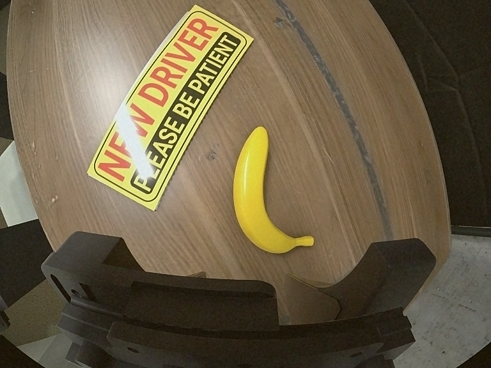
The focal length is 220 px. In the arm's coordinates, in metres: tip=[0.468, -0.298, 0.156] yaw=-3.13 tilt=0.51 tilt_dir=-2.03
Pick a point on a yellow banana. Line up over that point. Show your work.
Yellow banana: pixel (249, 218)
Where the gripper would land: (222, 237)
Offset right in the picture ≈ 0.024 m
Offset up in the picture ≈ 0.030 m
Picture right, in the arm's axes = (cos(yaw), sin(yaw)) = (cos(-3.13), sin(-3.13)) = (-1.000, -0.012)
Picture up, in the arm's axes = (-sin(yaw), cos(yaw)) = (0.012, -1.000)
Move = offset right × picture right + offset up × picture up = 0.024 × (-1.000, -0.012) + 0.030 × (0.012, -1.000) = (-0.024, -0.030) m
Target = tip + move = (0.468, -0.298) + (-0.024, -0.030) = (0.444, -0.328) m
Distance to move = √((-0.024)² + (-0.030)²) = 0.038 m
Lined up to begin with (within 0.02 m)? 0.038 ≥ 0.02, so no
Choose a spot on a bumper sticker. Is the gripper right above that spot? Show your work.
Bumper sticker: pixel (133, 141)
Where the gripper would land: (222, 237)
Offset right in the picture ≈ -0.112 m
Offset up in the picture ≈ 0.115 m
Picture right, in the arm's axes = (cos(yaw), sin(yaw)) = (cos(-3.13), sin(-3.13)) = (-1.000, -0.012)
Picture up, in the arm's axes = (-sin(yaw), cos(yaw)) = (0.012, -1.000)
Move = offset right × picture right + offset up × picture up = -0.112 × (-1.000, -0.012) + 0.115 × (0.012, -1.000) = (0.113, -0.114) m
Target = tip + move = (0.468, -0.298) + (0.113, -0.114) = (0.581, -0.412) m
Distance to move = √(0.113² + (-0.114)²) = 0.161 m
Lined up (within 0.02 m)? 0.161 ≥ 0.02, so no
